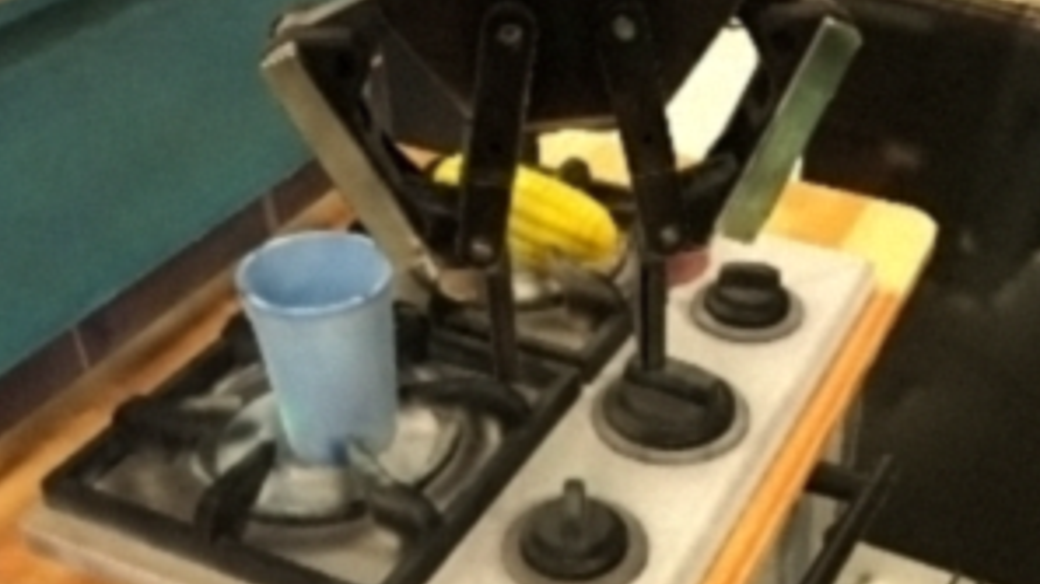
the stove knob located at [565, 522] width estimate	0.031 m
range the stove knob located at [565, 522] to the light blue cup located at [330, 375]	0.090 m
